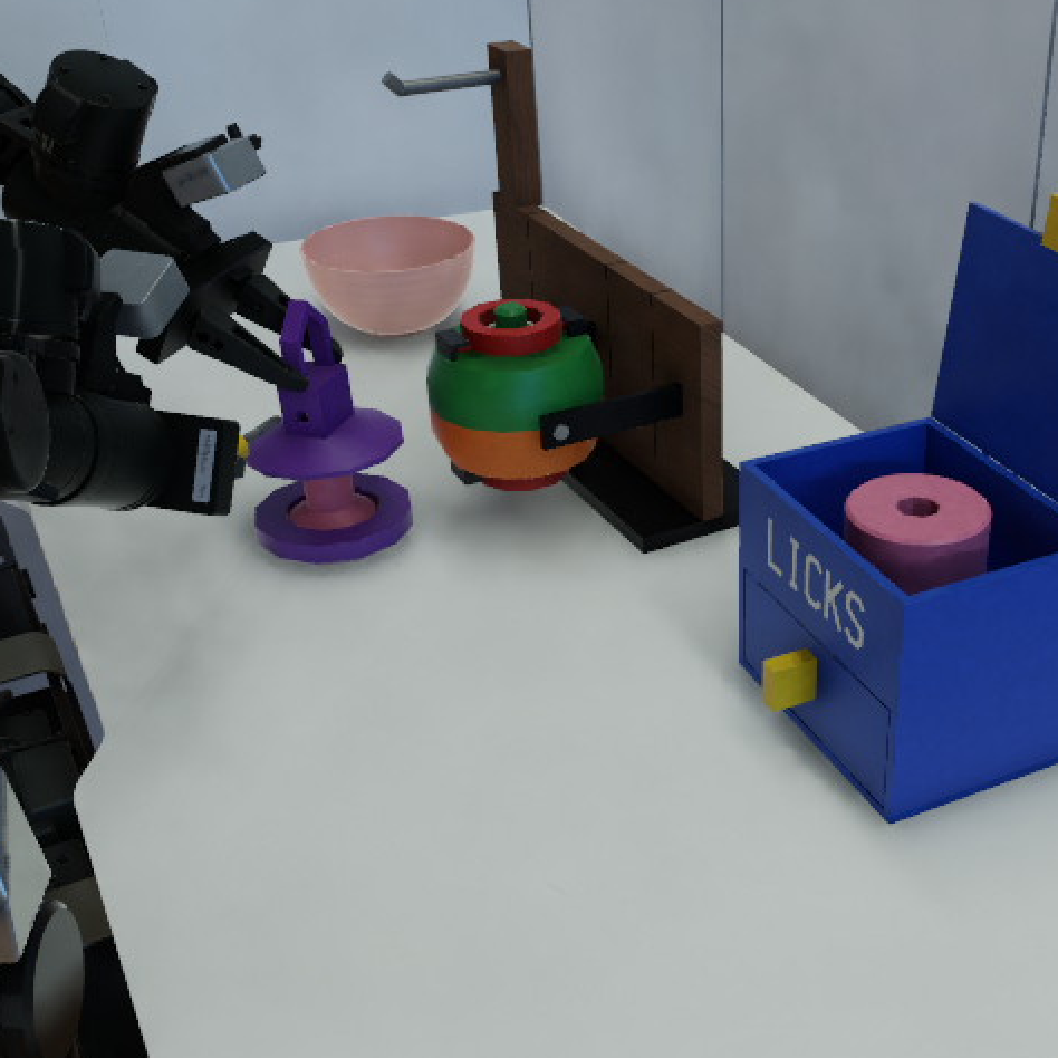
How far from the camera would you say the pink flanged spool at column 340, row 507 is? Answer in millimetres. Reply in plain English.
About 1006 millimetres from the camera.
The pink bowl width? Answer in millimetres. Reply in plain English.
131 millimetres, roughly.
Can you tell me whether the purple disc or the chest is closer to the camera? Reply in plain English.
It's the chest.
